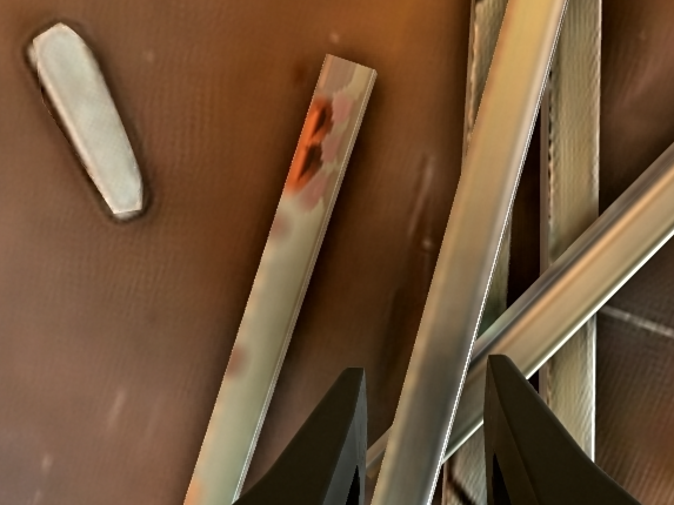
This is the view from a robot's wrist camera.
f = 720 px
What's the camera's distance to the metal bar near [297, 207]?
6.7 in.
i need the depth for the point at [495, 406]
3.8 in.
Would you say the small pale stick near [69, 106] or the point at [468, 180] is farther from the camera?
The small pale stick near [69, 106].
